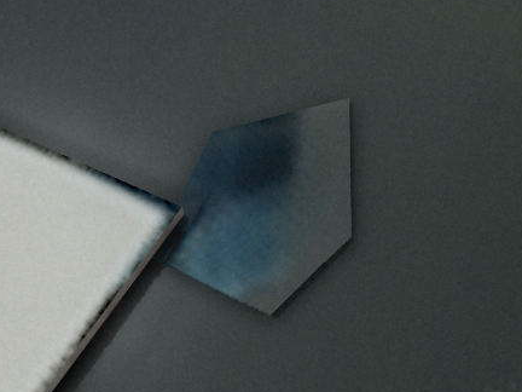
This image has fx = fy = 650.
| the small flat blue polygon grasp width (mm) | 74 |
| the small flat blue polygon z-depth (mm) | 268 |
